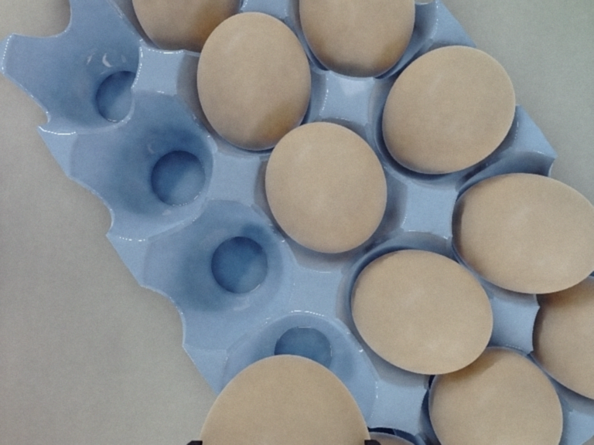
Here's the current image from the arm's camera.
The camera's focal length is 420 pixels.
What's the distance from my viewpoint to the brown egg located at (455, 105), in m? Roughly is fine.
0.13 meters
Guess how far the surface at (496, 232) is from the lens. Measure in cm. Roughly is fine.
13 centimeters
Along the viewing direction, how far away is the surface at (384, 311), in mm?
131 millimeters
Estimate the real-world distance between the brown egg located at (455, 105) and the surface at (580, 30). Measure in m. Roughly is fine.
0.11 meters
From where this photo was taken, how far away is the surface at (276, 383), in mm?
91 millimeters
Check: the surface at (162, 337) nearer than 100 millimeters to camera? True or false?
false
